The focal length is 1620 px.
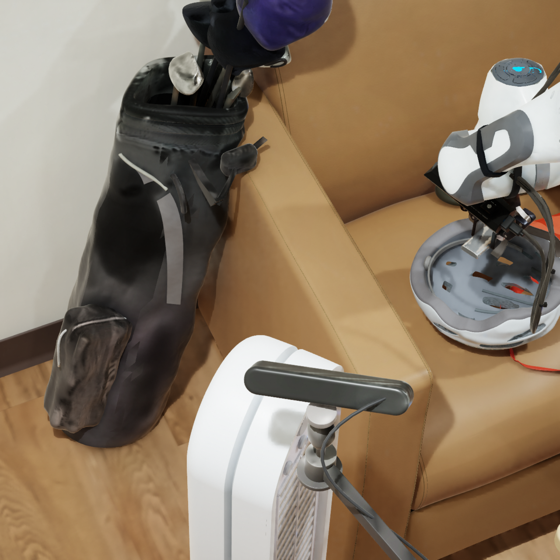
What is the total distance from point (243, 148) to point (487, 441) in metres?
0.592

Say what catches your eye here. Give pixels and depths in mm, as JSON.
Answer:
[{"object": "golf club", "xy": [290, 22], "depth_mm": 2299}]

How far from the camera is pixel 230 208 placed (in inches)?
103.54

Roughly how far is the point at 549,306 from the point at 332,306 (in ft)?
1.159

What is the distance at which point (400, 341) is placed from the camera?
230.8 centimetres

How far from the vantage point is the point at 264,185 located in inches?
97.88

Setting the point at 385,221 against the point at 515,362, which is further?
the point at 385,221

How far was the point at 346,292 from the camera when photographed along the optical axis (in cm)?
236.0

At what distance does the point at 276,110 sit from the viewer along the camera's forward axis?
101.96 inches

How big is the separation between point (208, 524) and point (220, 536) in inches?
0.91

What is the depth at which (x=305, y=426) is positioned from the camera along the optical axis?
187.9cm

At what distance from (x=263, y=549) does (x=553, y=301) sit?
75.0 cm

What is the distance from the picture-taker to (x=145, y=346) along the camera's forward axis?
2.809 meters

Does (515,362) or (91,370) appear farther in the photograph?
(91,370)

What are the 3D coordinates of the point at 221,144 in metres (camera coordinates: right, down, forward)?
(-0.091, -0.210, 2.503)

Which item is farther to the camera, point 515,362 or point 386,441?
point 515,362

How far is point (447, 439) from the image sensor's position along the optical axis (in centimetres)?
249.8

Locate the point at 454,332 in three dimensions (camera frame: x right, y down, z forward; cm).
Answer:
(26.9, 8.1, 249.2)
